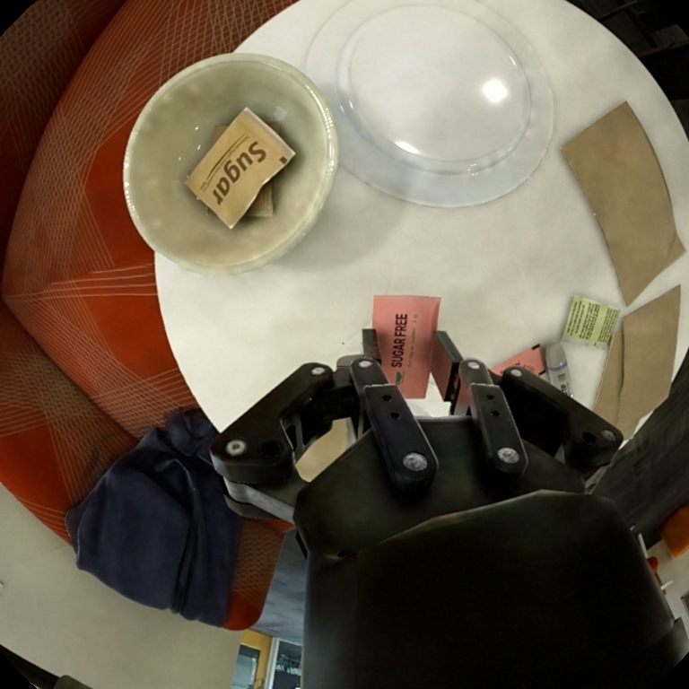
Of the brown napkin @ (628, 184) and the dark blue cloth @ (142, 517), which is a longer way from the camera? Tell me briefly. The dark blue cloth, by depth.
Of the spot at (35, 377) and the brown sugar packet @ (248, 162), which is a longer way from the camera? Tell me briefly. The spot at (35, 377), by depth.
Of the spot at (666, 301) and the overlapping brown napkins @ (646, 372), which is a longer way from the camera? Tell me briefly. The overlapping brown napkins @ (646, 372), by depth.
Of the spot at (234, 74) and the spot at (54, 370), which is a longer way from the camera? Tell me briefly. The spot at (54, 370), by depth.
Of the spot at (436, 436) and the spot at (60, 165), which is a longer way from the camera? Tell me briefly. The spot at (60, 165), by depth.
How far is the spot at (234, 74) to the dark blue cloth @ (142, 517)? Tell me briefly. Approximately 0.713 m.
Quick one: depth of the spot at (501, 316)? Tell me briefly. 0.237 m.
